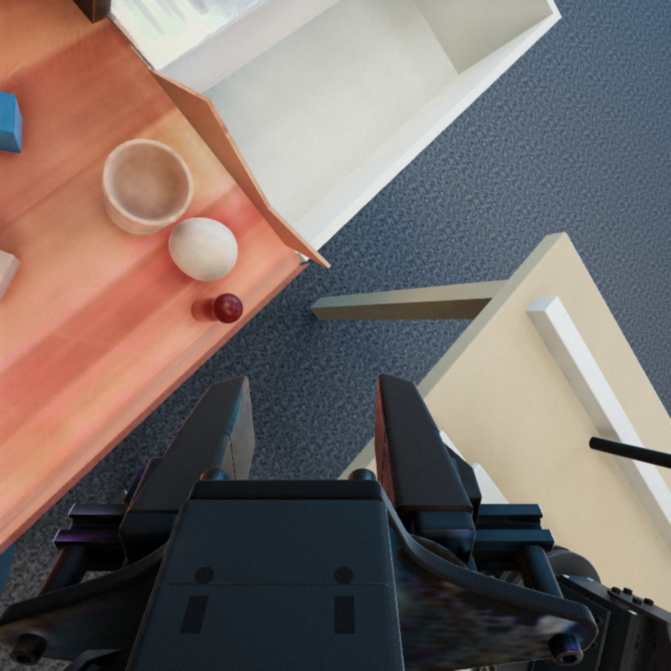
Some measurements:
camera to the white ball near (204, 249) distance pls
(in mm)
297 mm.
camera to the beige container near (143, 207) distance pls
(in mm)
286 mm.
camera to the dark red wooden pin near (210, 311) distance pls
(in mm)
296 mm.
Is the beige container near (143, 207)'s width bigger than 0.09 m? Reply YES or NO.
NO.
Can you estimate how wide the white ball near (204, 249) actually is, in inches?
1.6 in.
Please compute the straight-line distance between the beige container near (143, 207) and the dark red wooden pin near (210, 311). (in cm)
7.0 cm.
